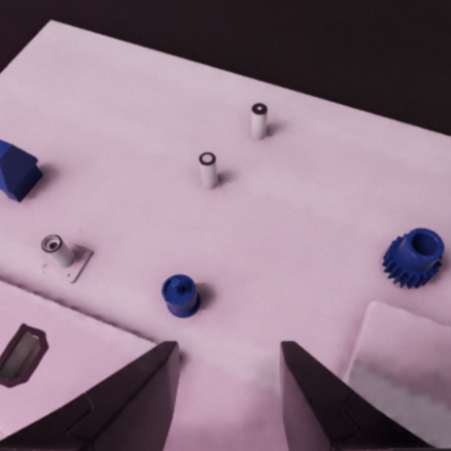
To land the fingertips on the small blue stepped cylinder, translate the gripper 2.2 centimeters left, 0.2 centimeters up and 4.8 centimeters forward.
The horizontal offset in the image from the tool tip to point (139, 308) is 4.2 centimeters left.
Along the tool axis, point (421, 146) sits beyond the tool tip by 12.3 centimeters.
Along the gripper's pointing direction, point (139, 308) lies ahead of the fingertips by 5.8 centimeters.
For pointing at point (421, 146), the required shift in the wrist image is up.
The off-center distance of point (421, 146) from the gripper centerline is 9.5 centimeters right.
